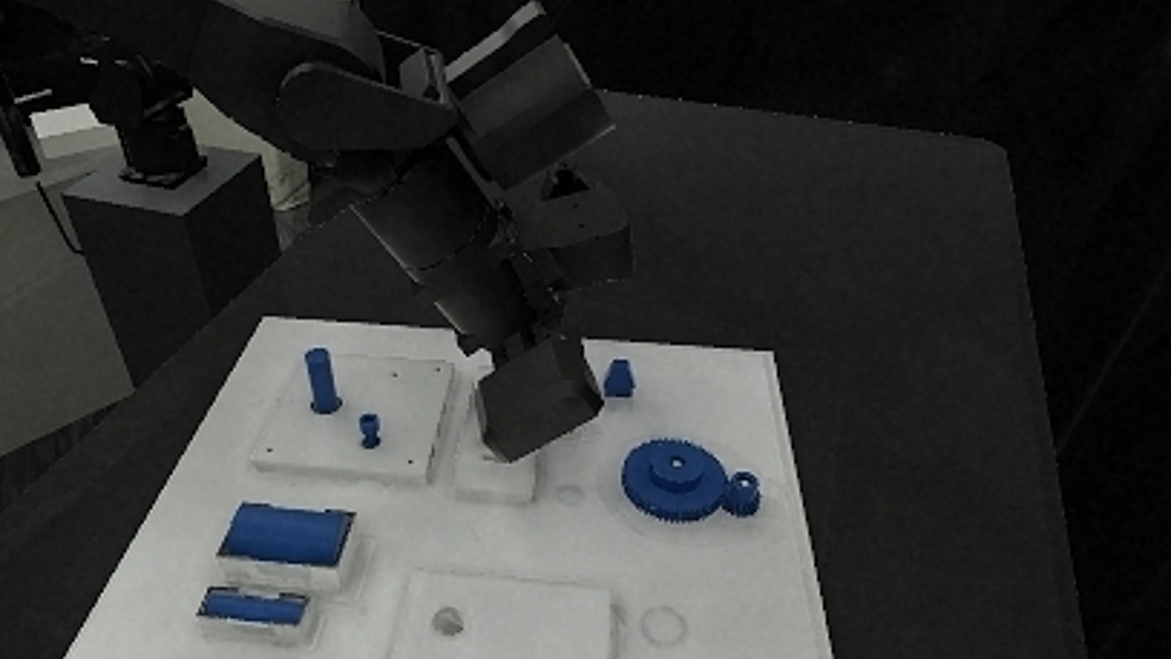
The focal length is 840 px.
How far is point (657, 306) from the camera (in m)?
0.669
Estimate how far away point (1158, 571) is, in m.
1.123
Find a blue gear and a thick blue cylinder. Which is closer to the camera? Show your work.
Blue gear: pixel (700, 479), depth ≈ 49.4 cm
Thick blue cylinder: pixel (283, 533), depth ≈ 44.5 cm
Depths: 44.5 < 49.4
Closer: thick blue cylinder
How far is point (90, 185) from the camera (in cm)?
83.3
